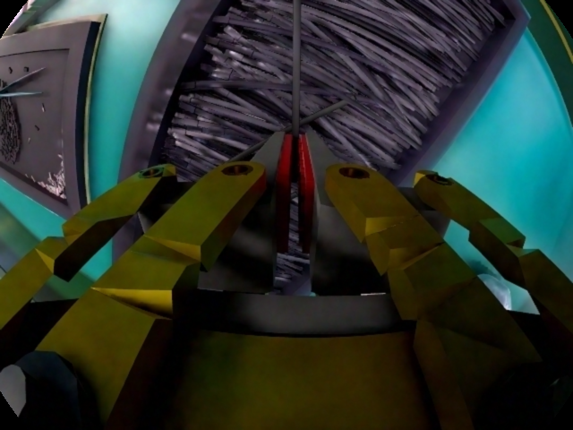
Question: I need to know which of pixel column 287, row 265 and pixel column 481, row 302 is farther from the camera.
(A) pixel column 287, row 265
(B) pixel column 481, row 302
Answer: A

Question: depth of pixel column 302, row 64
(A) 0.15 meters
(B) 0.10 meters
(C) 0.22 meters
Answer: B

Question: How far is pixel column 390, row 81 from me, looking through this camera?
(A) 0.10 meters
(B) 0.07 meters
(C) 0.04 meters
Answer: A

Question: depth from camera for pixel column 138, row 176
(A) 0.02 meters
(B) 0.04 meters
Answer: B

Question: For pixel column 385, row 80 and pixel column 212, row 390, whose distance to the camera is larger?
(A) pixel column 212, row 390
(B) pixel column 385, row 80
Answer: B

